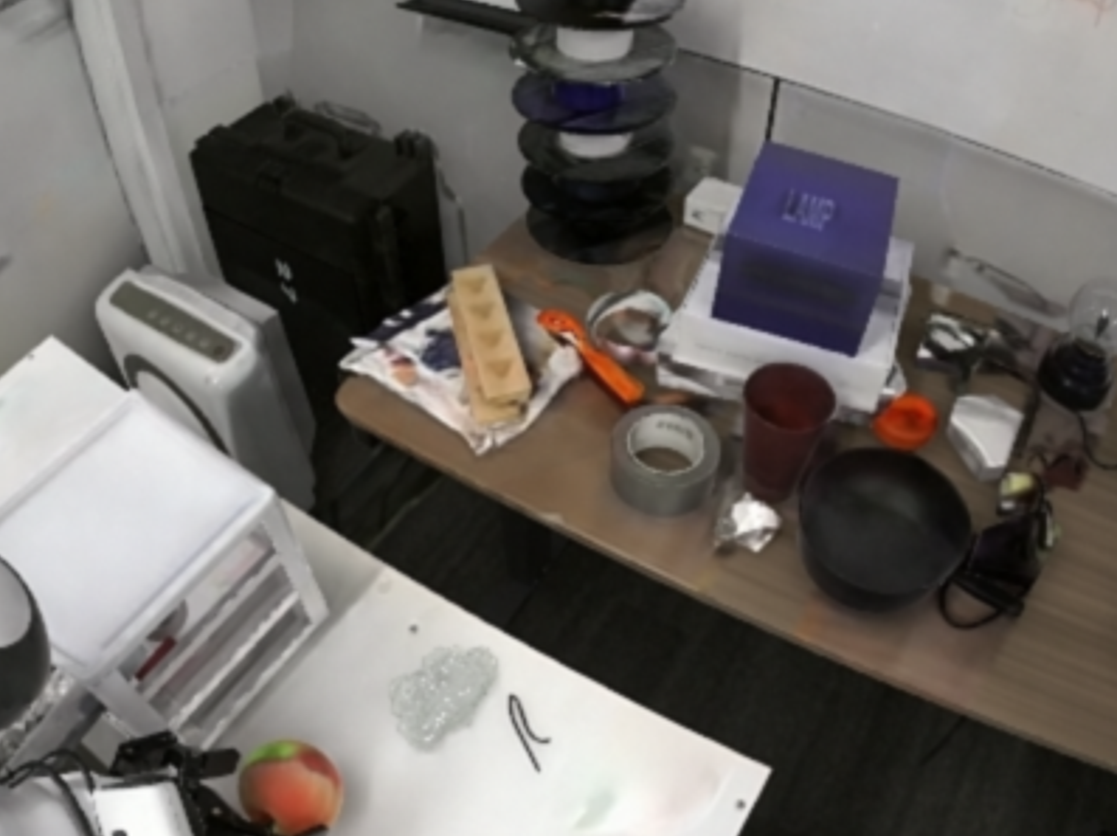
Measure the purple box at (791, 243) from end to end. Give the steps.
True size ≈ 14.9 cm
Opposite edges: (729, 225), (884, 270)
Size in the image = √((884 − 729)² + (270 − 225)²) = 161 px
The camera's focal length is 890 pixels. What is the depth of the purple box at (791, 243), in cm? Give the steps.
Distance = focal length × true size ÷ size in the image = 890 × 14.9 ÷ 161 = 82.4 cm
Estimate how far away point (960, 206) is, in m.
1.16
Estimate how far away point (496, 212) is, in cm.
163.1
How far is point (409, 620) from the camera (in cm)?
69.8
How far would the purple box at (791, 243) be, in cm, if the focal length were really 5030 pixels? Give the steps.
Distance = focal length × true size ÷ size in the image = 5030 × 14.9 ÷ 161 = 465.5 cm
